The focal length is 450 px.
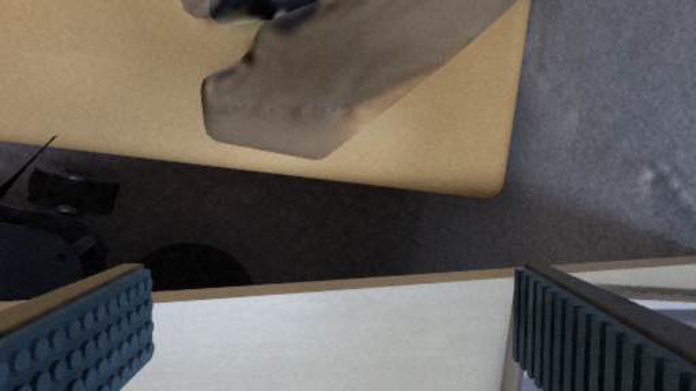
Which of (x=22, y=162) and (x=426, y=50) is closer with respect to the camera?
(x=426, y=50)

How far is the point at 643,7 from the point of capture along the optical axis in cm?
50.3

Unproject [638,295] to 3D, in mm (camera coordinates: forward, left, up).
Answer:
(351, -224, -77)

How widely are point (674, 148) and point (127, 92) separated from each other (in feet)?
1.939

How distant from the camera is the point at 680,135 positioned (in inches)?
17.31

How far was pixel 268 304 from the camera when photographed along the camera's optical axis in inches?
11.44

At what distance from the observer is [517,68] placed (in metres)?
0.654

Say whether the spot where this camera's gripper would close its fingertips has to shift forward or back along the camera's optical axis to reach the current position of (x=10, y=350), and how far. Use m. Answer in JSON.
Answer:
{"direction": "back", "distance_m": 0.059}

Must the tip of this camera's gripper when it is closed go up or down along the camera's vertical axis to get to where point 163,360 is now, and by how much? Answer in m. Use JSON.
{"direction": "down", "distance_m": 0.074}

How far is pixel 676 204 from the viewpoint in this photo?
434 mm

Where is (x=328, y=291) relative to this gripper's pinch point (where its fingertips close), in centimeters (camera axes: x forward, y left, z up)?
(17.7, 1.0, -3.6)

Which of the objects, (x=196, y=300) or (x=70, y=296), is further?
(x=196, y=300)

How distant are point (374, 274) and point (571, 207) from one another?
0.580 metres

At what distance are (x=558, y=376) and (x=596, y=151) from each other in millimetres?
533

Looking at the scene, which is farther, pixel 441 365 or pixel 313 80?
pixel 313 80

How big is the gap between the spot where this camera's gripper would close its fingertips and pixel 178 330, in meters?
0.193

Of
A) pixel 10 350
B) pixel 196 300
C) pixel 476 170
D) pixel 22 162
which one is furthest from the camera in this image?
pixel 22 162

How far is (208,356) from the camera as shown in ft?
0.932

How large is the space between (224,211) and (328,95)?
567 mm

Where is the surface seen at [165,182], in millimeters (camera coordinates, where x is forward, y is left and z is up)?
(949, 382, 27)

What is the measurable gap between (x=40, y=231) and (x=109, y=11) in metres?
0.344

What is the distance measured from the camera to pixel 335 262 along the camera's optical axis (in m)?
1.054

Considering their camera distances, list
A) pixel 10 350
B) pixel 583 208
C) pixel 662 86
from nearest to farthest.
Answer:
1. pixel 10 350
2. pixel 662 86
3. pixel 583 208

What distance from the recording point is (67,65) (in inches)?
20.40

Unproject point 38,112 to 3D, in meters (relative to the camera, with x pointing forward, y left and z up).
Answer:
(0.516, 0.351, 0.095)

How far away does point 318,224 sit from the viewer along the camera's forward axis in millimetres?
1037

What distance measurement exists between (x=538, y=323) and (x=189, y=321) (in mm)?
236
